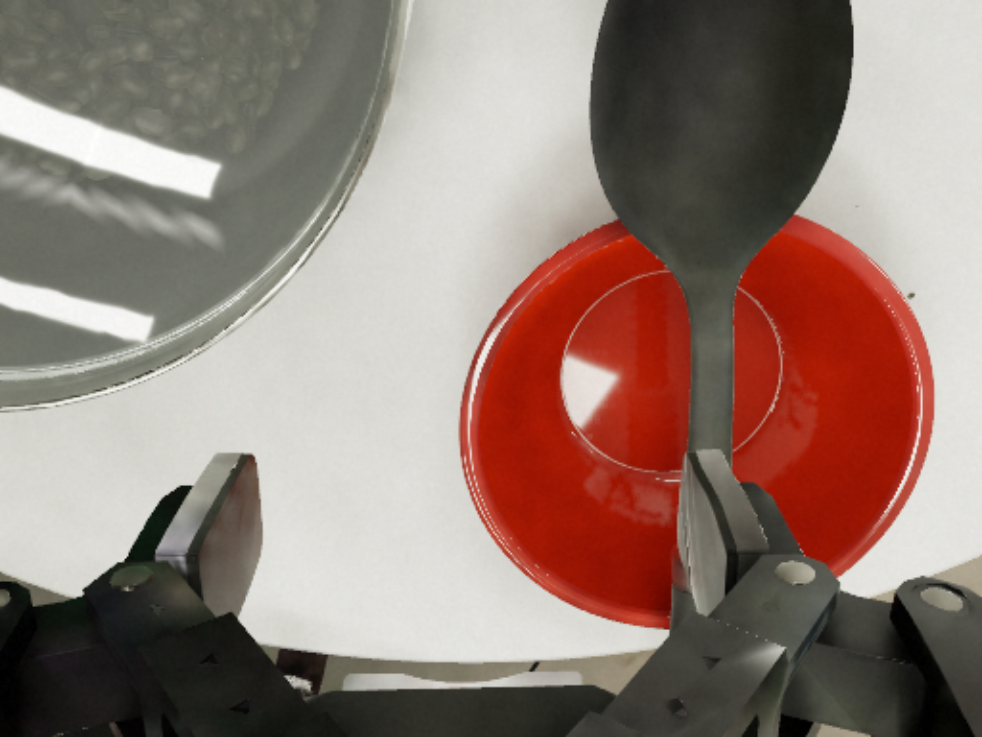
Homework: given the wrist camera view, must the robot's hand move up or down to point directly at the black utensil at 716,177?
up
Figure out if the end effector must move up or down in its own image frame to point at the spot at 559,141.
up
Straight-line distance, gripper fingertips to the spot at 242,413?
approx. 9.3 inches
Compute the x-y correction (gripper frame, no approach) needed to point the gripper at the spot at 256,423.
left: 3.6 inches / down: 3.4 inches
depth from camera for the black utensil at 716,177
approx. 12.6 inches
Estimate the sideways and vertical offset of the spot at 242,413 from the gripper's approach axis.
left: 3.8 inches / down: 3.3 inches
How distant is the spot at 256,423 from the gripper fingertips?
approx. 9.3 inches
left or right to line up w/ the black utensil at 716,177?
right
